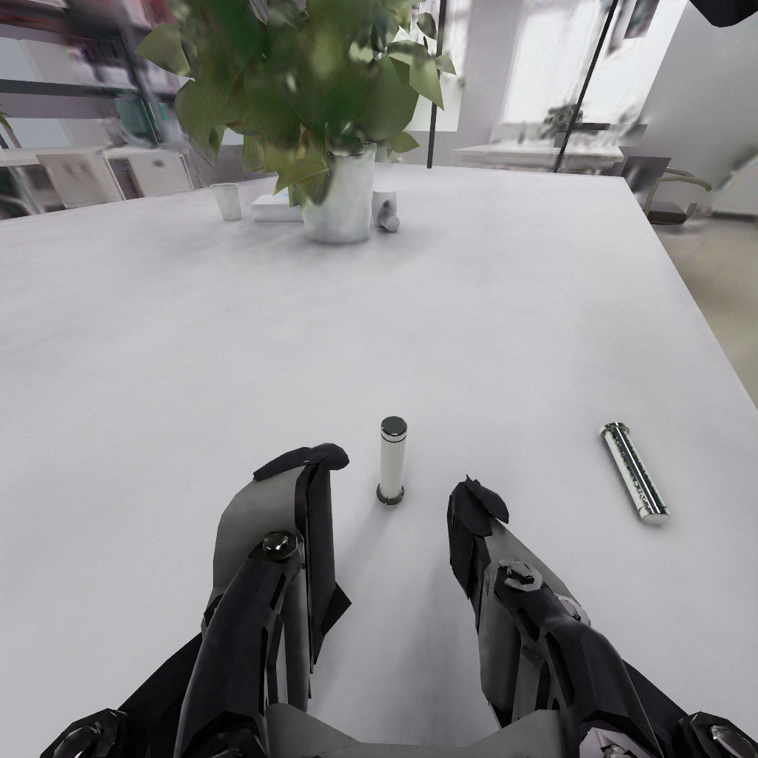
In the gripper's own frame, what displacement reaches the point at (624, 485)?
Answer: right 5.4 inches / down 1.0 inches / forward 2.1 inches
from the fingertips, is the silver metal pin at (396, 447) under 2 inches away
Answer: yep
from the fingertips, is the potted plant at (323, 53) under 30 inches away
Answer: yep
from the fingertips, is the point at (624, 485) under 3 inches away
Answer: nope
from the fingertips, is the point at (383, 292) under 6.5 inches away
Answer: nope
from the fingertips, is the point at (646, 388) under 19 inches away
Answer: yep
